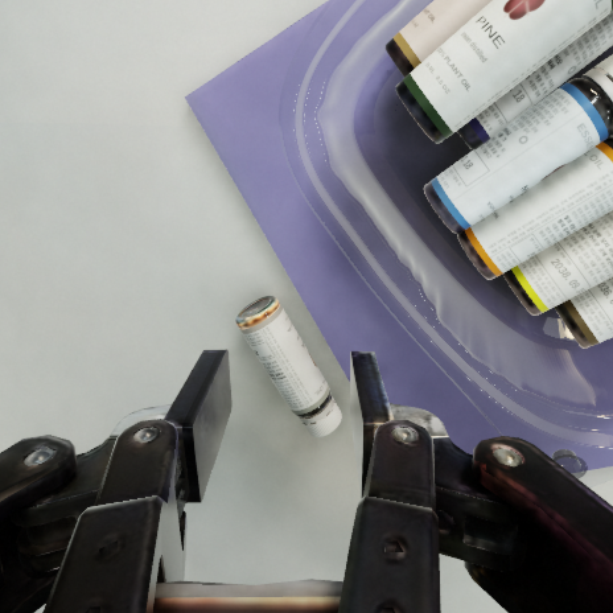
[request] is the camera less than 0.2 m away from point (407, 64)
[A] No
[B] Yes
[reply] [B]
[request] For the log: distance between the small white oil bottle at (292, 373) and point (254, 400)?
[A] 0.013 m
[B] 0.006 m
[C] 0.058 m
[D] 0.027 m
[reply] [C]
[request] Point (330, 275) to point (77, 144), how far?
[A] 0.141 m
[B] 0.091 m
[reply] [A]
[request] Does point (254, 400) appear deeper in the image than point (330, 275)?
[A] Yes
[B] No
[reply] [A]
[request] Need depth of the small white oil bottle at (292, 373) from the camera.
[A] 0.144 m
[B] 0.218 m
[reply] [B]
